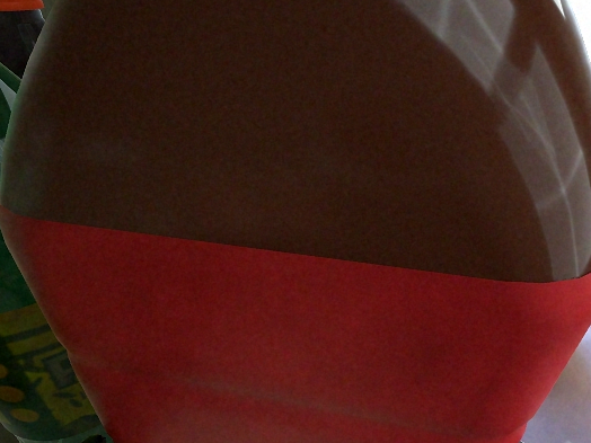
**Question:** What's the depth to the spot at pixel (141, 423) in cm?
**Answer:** ~7.0 cm

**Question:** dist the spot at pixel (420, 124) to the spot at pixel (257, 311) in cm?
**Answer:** ~2.9 cm

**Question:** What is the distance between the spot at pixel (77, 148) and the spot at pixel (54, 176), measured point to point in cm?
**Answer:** ~0.5 cm

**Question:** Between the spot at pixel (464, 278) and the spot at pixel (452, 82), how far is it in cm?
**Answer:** ~1.9 cm

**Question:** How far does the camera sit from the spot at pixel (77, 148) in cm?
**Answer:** ~4.3 cm

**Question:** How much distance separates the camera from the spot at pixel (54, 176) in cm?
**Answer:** ~4.5 cm

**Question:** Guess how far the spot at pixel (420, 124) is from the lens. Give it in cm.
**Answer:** ~3.4 cm

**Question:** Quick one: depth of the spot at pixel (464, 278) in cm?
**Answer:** ~3.8 cm

